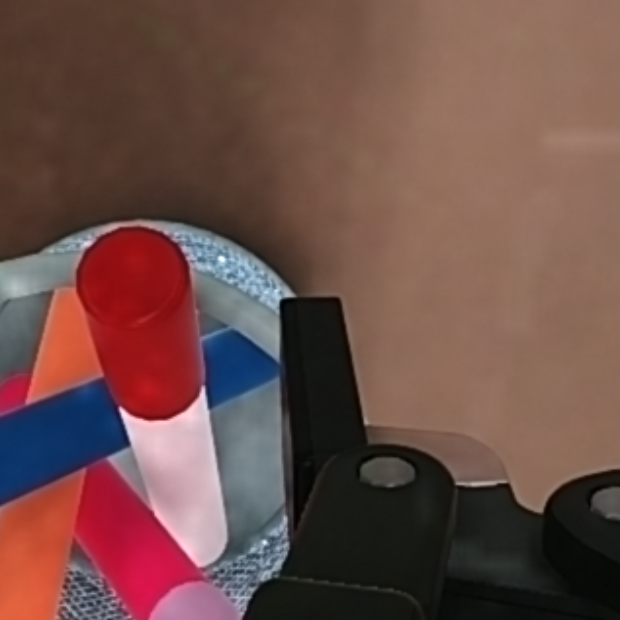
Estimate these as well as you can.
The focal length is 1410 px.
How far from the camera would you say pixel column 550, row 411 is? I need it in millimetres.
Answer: Approx. 317 millimetres
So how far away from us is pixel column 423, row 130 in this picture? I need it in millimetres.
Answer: Approx. 307 millimetres
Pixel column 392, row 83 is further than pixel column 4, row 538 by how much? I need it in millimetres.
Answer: Approx. 66 millimetres
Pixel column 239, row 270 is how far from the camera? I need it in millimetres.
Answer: Approx. 269 millimetres
